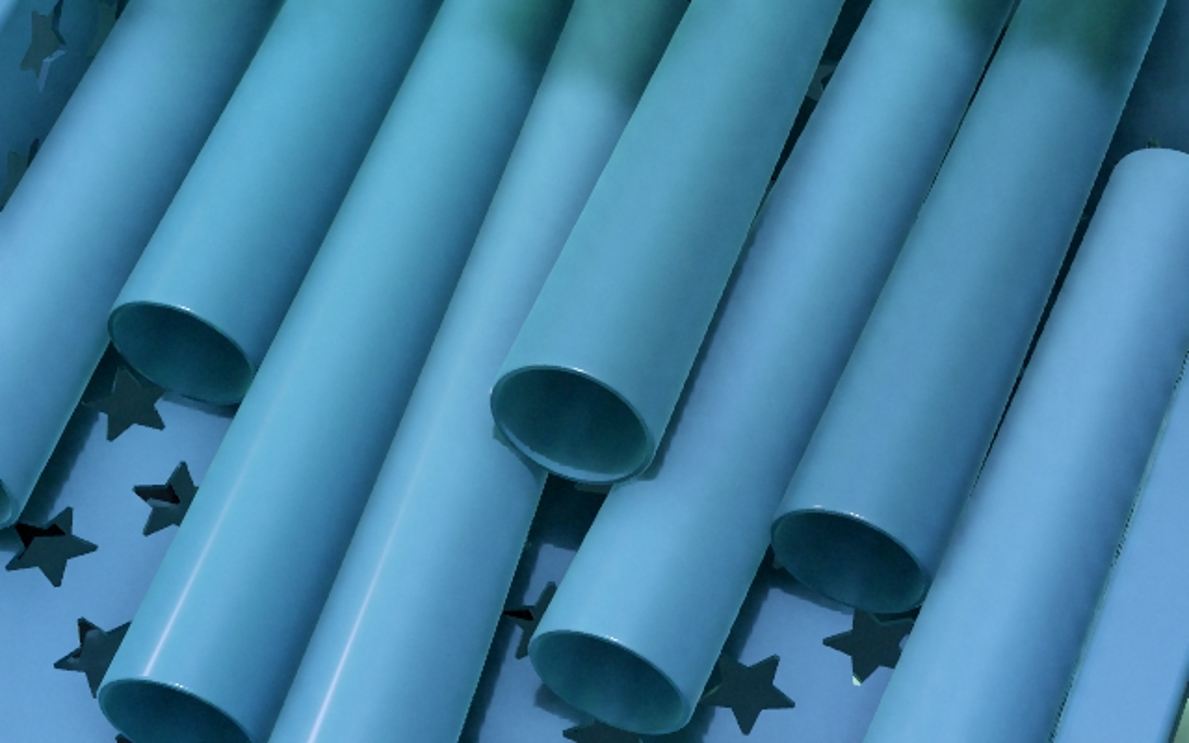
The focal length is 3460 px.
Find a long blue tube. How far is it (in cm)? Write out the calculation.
Pixel: (601, 370)
Opposite edges: (592, 192), (739, 254)
Size in the image = √((739 - 592)² + (254 - 192)²) = 160 px
True size ≈ 2.0 cm
Distance = focal length × true size / size in the image = 3460 × 2.0 / 160 = 43.2 cm
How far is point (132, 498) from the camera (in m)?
0.453
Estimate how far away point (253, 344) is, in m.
0.447
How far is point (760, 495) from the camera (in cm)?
43.2
